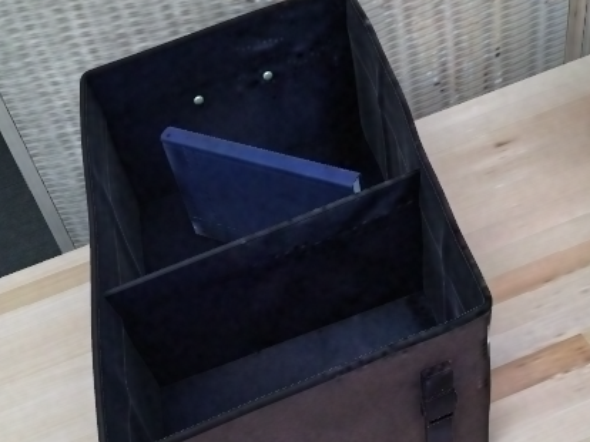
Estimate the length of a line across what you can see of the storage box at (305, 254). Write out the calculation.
Actual size ~ 30.4 cm
Opposite edges: (91, 347), (445, 195)
Size in the image = sqrt((445 - 91)**2 + (347 - 195)**2) = 385 px
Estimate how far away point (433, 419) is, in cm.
70.9
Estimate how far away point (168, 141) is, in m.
0.910
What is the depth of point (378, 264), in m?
0.850
